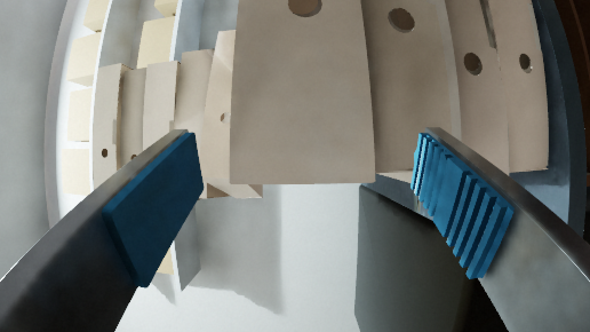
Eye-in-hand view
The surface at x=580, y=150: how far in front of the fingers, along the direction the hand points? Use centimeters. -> 4.4 cm.
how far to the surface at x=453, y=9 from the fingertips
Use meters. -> 0.156 m.
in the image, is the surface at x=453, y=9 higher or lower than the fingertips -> Higher.
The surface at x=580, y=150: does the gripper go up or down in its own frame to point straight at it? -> Down.
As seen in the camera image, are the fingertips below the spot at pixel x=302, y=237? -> No.
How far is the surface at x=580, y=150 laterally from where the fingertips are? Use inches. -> 8.7 in to the right.
